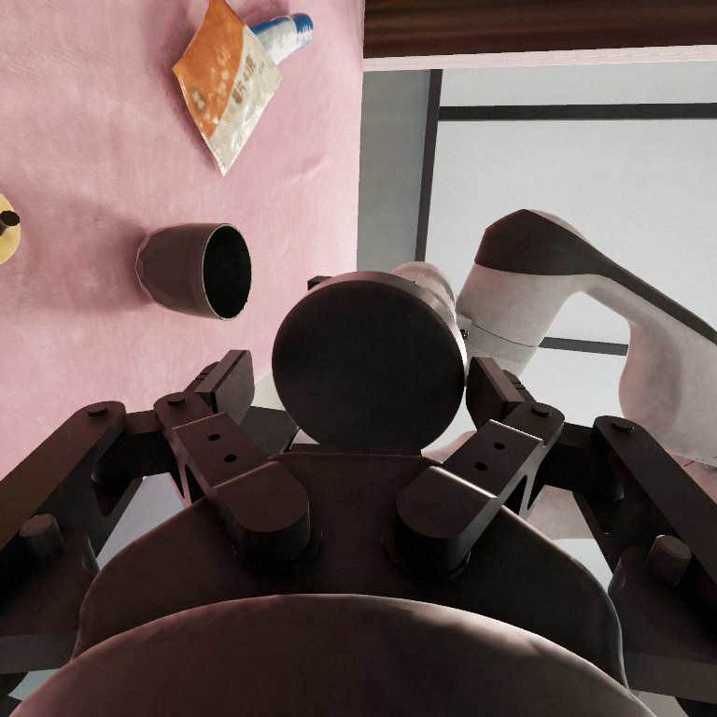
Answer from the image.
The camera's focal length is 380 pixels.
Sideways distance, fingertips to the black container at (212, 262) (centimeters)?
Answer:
13.5 cm to the left
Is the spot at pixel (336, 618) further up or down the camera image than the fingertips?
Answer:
down
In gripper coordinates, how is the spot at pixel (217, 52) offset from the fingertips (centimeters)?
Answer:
12.6 cm to the left, 17.5 cm up, 25.6 cm forward
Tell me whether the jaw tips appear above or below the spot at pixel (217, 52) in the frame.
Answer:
below
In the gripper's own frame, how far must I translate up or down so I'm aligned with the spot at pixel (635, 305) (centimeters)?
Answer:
3.1 cm down
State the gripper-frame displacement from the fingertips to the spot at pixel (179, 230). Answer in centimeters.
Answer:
13.5 cm to the left, 4.1 cm up, 15.0 cm forward
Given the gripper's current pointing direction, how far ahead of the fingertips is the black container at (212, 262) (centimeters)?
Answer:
approx. 20.1 cm
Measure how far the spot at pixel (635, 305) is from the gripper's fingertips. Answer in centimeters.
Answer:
approx. 33.0 cm
